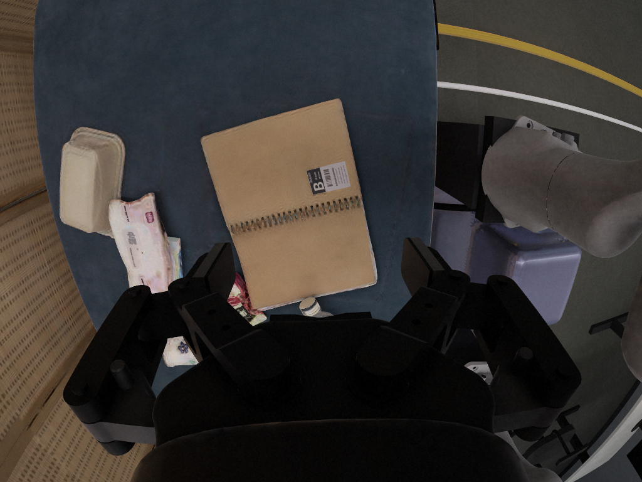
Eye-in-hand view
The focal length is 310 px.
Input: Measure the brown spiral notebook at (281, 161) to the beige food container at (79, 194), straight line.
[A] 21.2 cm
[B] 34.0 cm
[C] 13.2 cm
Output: [B]
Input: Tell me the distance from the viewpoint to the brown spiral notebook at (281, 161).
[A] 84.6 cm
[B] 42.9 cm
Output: [B]
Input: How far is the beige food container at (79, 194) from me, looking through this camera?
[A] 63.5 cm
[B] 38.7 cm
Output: [B]
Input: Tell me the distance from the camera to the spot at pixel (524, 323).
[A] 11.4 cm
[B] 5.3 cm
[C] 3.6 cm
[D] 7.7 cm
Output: [D]
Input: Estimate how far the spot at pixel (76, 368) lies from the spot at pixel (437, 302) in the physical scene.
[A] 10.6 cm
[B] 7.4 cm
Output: [A]
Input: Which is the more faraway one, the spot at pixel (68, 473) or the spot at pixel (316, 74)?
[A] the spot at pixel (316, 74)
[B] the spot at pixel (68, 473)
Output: [B]
